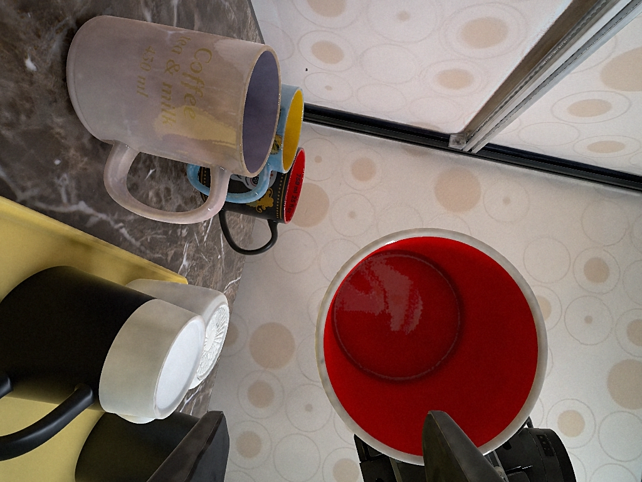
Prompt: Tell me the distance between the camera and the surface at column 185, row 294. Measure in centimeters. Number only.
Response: 31.2

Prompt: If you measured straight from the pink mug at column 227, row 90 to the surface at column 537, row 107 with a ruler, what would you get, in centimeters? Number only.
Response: 60.8

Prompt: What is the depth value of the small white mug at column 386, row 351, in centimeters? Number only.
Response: 19.7

